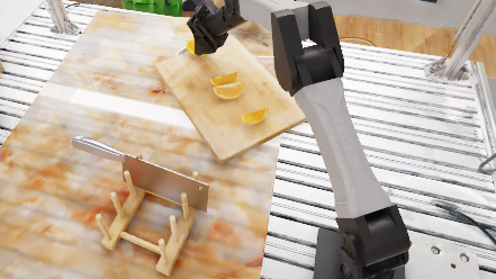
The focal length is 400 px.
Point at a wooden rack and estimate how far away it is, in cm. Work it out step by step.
Pixel: (182, 223)
Opposite edges: (114, 206), (185, 238)
Size in pixels = sqrt((185 - 114)^2 + (238 - 206)^2) = 78 px
Physical size ≈ 13.8 cm
Distance from the camera = focal length * physical size / size in pixels = 400 * 13.8 / 78 = 70.8 cm
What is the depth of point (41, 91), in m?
1.001
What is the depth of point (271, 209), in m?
0.761
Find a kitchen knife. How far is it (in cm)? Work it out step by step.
Pixel: (173, 187)
Opposite edges: (72, 145), (207, 199)
Size in pixels = sqrt((207 - 72)^2 + (199 - 145)^2) = 145 px
Physical size ≈ 28.6 cm
Distance from the camera = focal length * physical size / size in pixels = 400 * 28.6 / 145 = 78.9 cm
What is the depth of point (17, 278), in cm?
69.4
